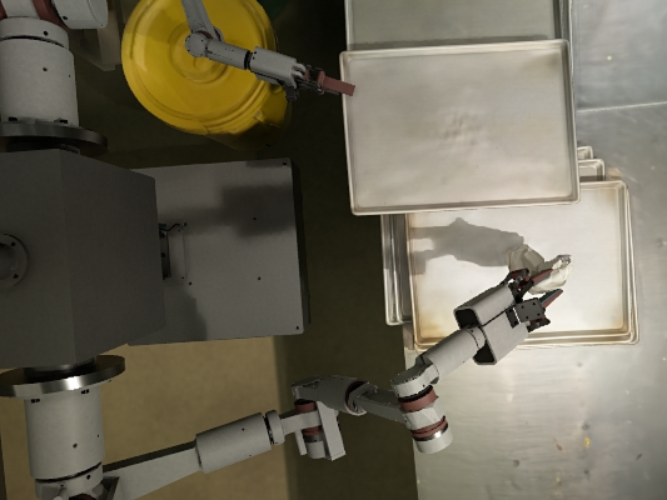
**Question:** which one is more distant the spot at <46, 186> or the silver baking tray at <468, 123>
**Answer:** the silver baking tray at <468, 123>

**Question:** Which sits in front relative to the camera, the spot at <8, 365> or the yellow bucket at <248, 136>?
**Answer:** the spot at <8, 365>

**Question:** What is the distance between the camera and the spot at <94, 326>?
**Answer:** 0.678 metres

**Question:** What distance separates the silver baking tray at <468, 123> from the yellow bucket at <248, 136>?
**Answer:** 0.874 metres

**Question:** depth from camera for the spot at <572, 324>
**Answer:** 1.015 metres

